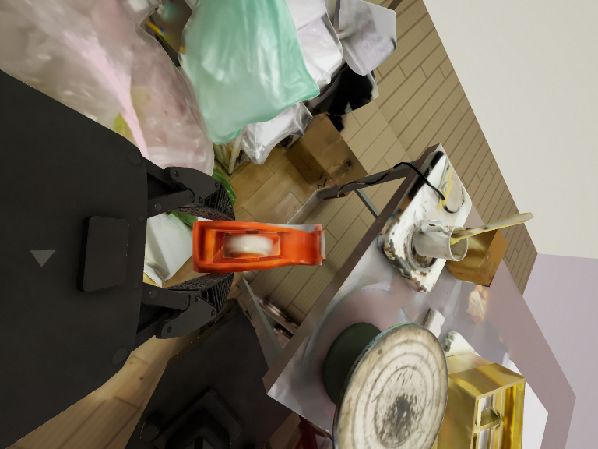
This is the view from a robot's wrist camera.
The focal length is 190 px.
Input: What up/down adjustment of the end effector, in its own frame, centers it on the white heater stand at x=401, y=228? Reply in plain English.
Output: The gripper's vertical error to the white heater stand at x=401, y=228, expressed in its own frame, is 4 centimetres up.
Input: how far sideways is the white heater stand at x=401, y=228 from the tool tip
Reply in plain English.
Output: The left/right gap between the gripper fingers and the white heater stand at x=401, y=228 measures 30 centimetres right.
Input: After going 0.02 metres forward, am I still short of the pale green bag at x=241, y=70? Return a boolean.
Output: true
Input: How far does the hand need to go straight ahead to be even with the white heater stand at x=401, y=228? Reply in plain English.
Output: The along-axis distance from the fingertips to the white heater stand at x=401, y=228 works out to 29 centimetres.
